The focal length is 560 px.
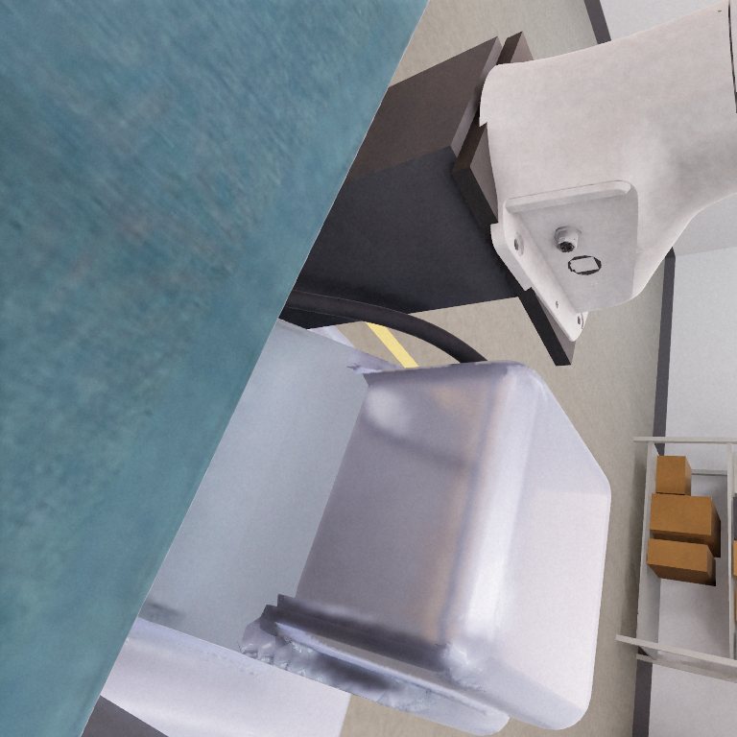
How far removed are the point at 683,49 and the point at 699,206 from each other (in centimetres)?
9.4

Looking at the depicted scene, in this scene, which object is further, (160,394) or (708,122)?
(708,122)

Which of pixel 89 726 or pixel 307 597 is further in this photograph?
pixel 307 597

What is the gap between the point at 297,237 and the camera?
238mm

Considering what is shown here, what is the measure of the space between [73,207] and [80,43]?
0.05 m

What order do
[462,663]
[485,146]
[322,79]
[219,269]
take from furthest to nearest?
[485,146]
[462,663]
[322,79]
[219,269]

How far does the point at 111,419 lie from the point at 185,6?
0.15m

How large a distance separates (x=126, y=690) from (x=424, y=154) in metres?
0.54

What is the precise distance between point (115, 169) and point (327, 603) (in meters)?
0.27

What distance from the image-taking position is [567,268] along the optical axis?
0.42 m

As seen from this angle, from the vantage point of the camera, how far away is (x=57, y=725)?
15.3cm

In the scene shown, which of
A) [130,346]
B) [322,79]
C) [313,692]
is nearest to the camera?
[130,346]

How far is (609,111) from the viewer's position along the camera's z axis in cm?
33.3

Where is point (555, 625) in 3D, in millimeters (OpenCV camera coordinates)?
(118, 162, 353)

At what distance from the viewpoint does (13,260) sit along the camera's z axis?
0.498ft

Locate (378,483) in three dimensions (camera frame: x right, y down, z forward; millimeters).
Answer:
(7, 76, 371)

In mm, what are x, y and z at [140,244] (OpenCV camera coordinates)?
(-74, -40, 181)

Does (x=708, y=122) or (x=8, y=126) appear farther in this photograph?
(x=708, y=122)

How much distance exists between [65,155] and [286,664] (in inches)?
13.22

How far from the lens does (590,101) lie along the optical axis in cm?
33.9

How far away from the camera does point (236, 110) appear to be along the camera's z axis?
21.7 centimetres

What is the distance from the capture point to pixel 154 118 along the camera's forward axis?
18.9cm

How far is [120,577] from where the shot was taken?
0.17m
